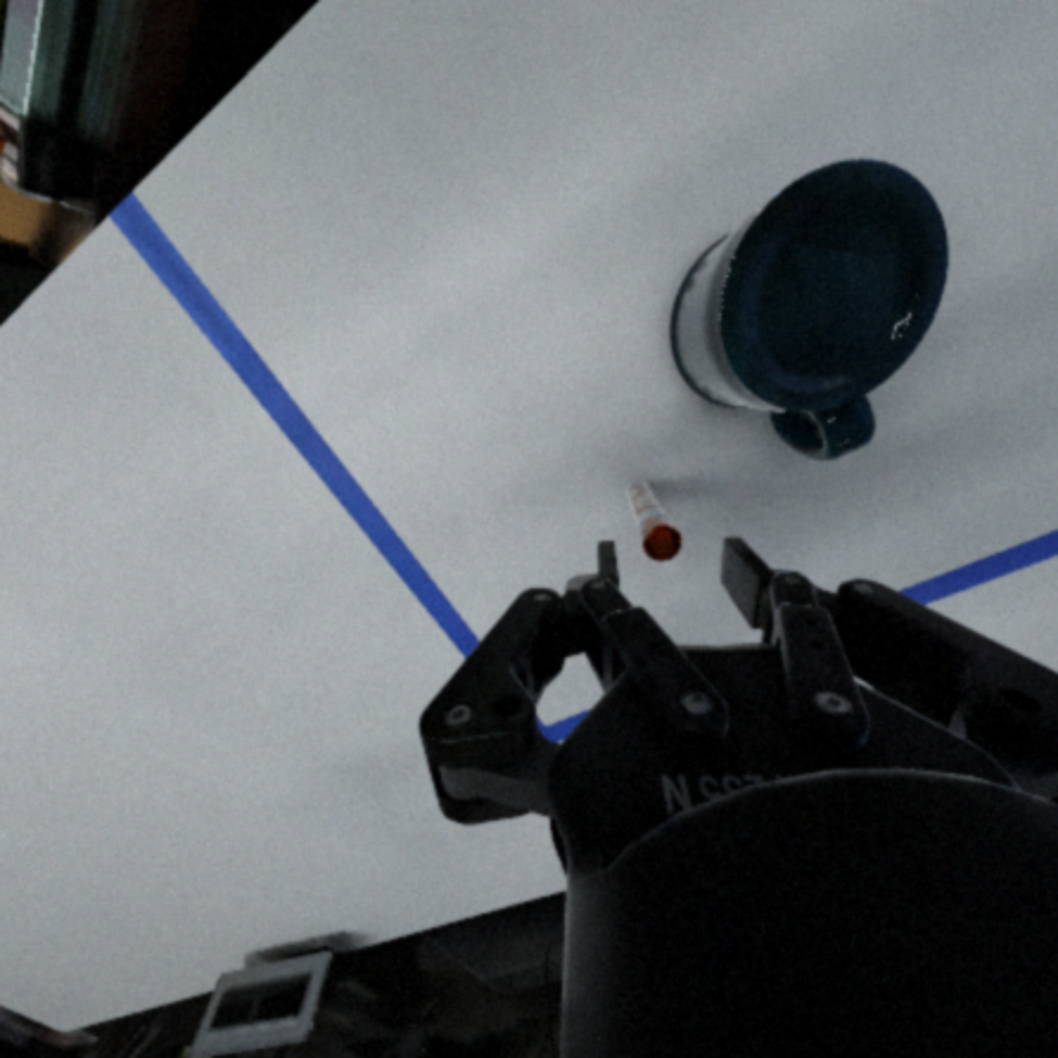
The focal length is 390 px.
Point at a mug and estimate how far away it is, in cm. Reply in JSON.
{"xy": [741, 314], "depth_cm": 16.8}
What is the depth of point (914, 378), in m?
0.259
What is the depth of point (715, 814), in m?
0.043
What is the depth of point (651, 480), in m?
0.292
